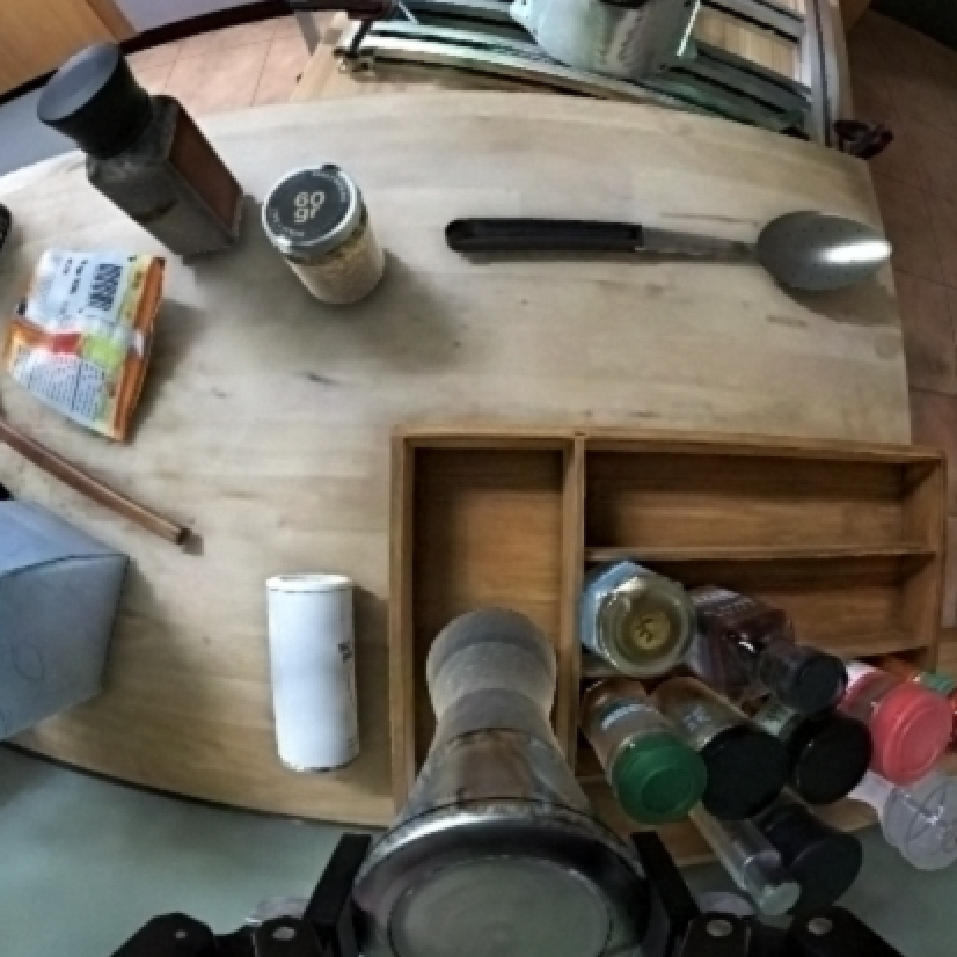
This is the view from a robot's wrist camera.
how far ahead along the gripper direction is the small white container at (320,698)
6.4 inches.
Find the offset of the blue tissue box at (40,605) from the fingertip point, expressed in the gripper frame.
Left by 10.2 inches, then up by 1.3 inches, then forward by 4.9 inches.
Left or right: which way must the jaws travel to line up with the small white container at (320,698)?
Left.
